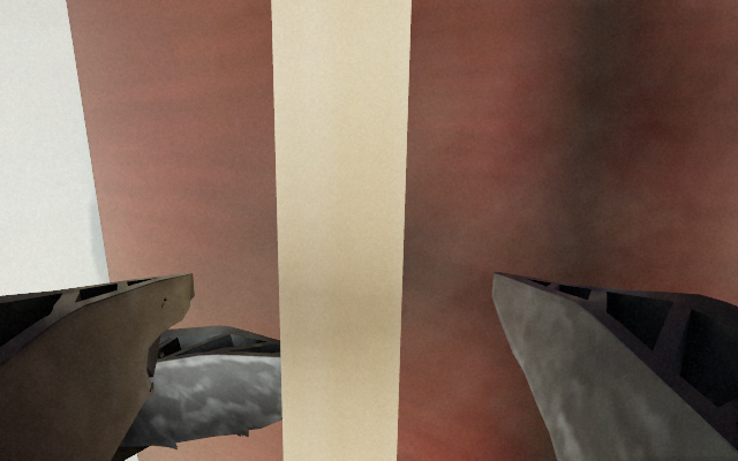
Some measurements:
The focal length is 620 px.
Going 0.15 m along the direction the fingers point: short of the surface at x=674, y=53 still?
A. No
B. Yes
A
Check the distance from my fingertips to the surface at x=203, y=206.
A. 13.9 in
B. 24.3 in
A
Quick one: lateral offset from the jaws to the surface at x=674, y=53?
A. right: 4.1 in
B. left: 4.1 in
A
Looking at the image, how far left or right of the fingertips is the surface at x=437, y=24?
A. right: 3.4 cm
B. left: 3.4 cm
A
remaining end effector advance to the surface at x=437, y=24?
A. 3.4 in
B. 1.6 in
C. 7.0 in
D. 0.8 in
C
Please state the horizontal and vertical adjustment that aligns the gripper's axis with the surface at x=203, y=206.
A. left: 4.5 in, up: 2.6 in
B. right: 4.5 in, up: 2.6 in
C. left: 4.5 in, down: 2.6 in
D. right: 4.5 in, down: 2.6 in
C
